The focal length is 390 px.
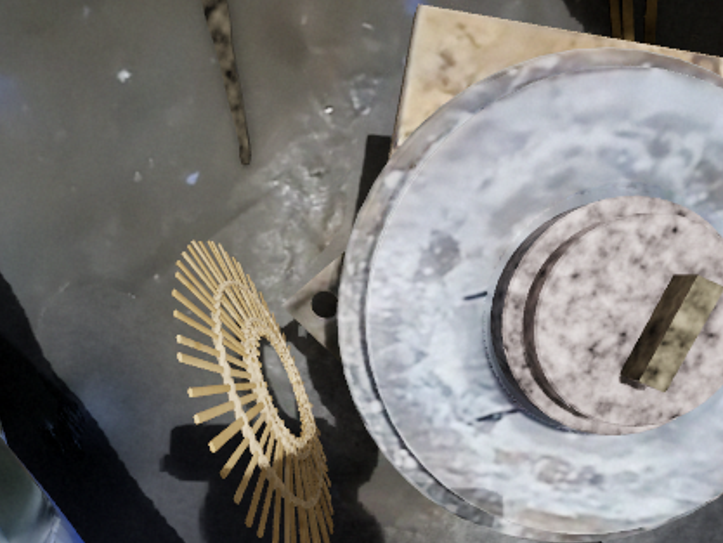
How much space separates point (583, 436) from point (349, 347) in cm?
11.5

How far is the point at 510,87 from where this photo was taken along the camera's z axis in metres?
0.189

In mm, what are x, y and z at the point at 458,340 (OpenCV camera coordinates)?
(43, 33, 177)

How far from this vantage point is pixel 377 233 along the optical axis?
183 mm

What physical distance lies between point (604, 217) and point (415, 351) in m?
0.092

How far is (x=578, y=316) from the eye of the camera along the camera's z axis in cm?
15.8

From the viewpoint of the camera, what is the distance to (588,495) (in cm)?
18.2

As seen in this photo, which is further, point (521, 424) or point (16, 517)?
point (16, 517)

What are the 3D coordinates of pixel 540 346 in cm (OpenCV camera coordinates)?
(6.9, 3.1, 15.6)

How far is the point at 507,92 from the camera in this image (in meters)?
0.189

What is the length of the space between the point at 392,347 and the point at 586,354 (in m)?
0.076

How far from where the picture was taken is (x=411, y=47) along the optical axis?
0.278 metres

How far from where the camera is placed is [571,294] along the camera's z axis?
15.7cm

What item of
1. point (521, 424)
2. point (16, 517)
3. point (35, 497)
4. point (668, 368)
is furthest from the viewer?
point (35, 497)

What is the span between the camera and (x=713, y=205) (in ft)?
0.615

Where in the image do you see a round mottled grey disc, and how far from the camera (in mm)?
(597, 274), 158 mm

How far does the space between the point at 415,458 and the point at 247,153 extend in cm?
35.3
